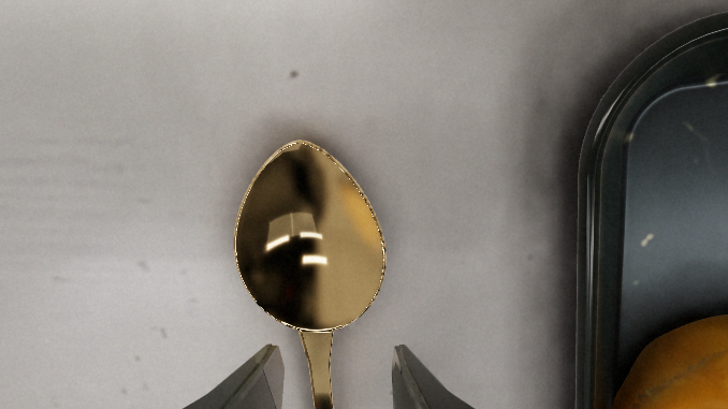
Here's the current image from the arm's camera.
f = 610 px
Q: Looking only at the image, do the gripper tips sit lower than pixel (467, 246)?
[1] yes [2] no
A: 1
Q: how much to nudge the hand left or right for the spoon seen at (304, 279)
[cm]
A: Left by 1.0 cm
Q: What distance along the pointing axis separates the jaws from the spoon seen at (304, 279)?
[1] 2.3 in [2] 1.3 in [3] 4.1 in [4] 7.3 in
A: 2
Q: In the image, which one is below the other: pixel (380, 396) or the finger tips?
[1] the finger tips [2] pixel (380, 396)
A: 2
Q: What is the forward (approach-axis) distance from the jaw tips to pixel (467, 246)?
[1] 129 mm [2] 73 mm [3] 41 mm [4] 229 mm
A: 3
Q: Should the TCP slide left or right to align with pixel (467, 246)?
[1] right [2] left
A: 1
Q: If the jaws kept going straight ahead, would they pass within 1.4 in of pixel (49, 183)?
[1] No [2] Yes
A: 1
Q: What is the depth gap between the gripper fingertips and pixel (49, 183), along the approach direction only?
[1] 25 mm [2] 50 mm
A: 2
